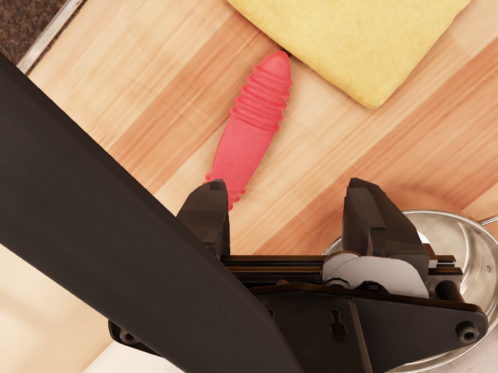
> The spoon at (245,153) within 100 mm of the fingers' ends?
Yes.
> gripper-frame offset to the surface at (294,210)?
Right 9 mm, down 38 mm and forward 68 mm.
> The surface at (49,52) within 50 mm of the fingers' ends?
No.
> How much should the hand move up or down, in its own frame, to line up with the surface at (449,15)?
Up 58 mm.
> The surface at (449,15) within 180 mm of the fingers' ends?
Yes.
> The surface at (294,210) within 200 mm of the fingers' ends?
Yes.
